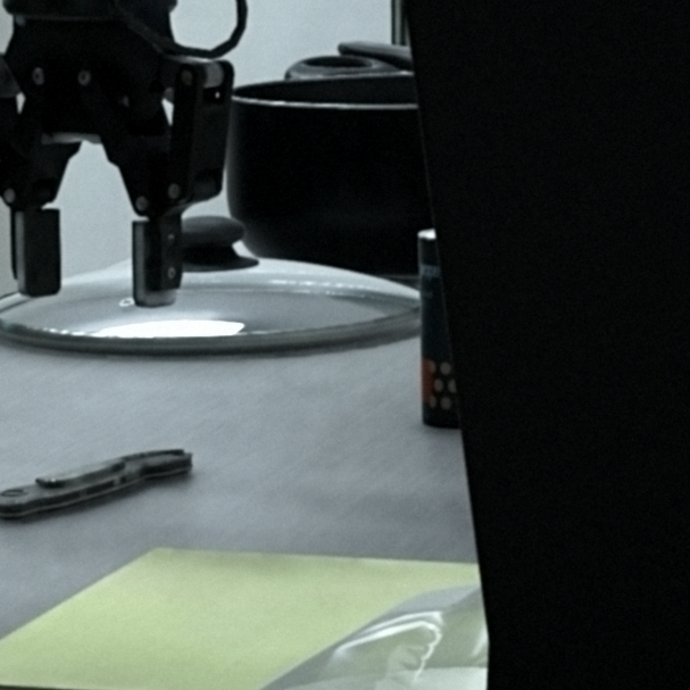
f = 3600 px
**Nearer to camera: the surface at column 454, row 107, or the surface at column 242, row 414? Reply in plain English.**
Closer: the surface at column 454, row 107

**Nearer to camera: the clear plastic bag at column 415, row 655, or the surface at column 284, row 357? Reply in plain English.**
Closer: the clear plastic bag at column 415, row 655

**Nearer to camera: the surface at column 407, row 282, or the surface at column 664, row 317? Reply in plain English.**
Closer: the surface at column 664, row 317

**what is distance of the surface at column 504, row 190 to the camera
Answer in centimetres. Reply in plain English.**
That's 65.1 centimeters.

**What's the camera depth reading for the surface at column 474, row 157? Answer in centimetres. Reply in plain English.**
It's about 65.1 centimeters away.

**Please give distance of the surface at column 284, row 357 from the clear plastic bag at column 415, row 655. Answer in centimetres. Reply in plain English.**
The distance is about 79.1 centimeters.

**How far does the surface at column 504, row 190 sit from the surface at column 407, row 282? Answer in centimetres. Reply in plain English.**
That's roughly 146.5 centimeters.

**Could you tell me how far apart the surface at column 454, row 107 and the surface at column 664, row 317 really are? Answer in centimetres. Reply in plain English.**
Best guess: 5.4 centimeters.

